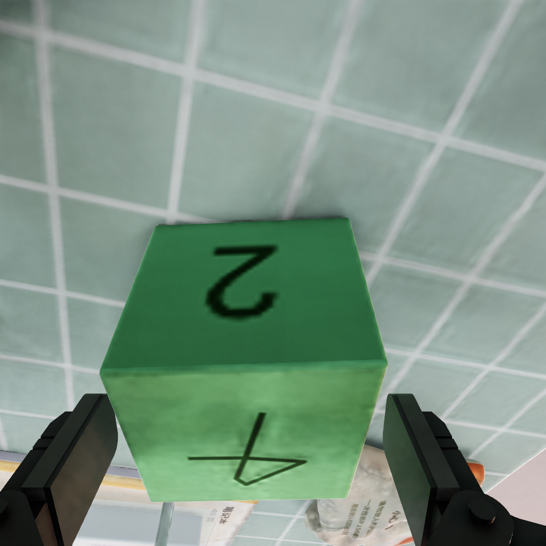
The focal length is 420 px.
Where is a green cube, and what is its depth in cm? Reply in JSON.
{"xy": [250, 321], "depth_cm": 10.8}
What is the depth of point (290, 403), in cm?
10.5
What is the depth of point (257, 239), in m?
0.136
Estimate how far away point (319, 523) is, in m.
0.263
